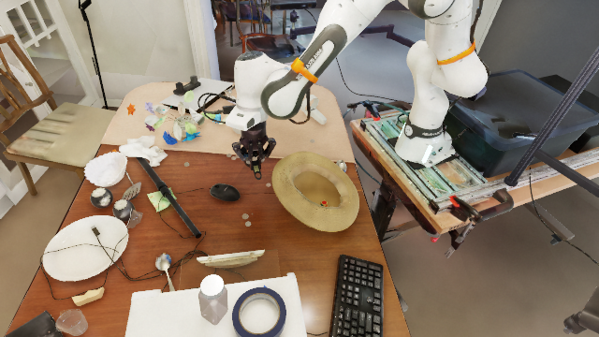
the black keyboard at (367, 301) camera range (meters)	0.90
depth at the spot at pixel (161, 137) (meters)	1.38
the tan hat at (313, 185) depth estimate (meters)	1.21
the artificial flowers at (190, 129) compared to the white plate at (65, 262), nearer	white plate
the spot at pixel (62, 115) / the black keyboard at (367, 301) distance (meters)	2.06
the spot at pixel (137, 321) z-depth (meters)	0.65
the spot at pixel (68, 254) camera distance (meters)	0.97
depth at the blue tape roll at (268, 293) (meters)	0.69
